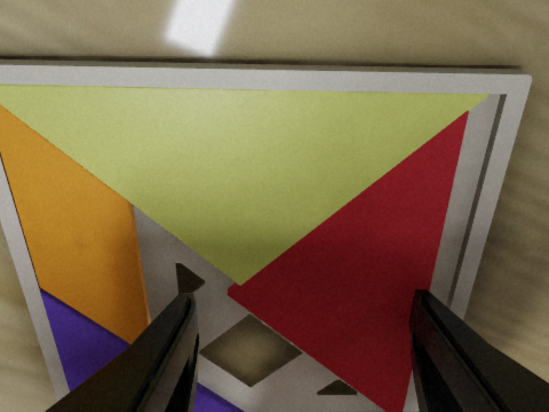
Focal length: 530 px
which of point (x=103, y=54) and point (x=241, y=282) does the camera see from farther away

It would be point (x=241, y=282).

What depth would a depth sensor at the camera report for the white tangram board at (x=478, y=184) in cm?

13.3cm.

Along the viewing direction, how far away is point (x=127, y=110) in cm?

The depth is 12.1cm.

